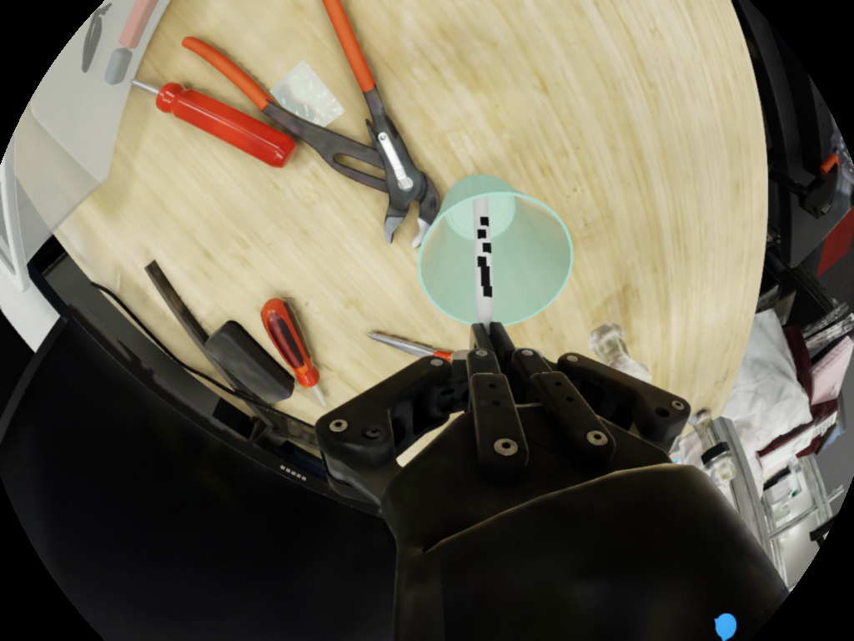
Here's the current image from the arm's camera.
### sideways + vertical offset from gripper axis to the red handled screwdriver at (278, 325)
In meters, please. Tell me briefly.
Go 0.162 m left and 0.024 m down.

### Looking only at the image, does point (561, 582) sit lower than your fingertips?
Yes.

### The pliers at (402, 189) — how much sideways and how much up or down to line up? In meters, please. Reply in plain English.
Needs 0.048 m left and 0.080 m up to point at the pliers.

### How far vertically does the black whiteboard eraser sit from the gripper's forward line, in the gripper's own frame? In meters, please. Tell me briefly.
Roughly 0.073 m down.

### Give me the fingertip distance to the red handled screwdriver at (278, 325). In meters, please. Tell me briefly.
0.182 m, roughly.

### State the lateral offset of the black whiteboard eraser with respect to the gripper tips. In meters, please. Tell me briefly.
0.222 m left.

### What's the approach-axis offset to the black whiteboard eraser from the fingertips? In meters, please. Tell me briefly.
0.107 m or so.

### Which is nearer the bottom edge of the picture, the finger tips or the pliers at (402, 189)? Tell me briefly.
The finger tips are closer to the bottom edge than the pliers at (402, 189).

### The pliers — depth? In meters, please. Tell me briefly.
The camera is 0.190 m from the pliers.

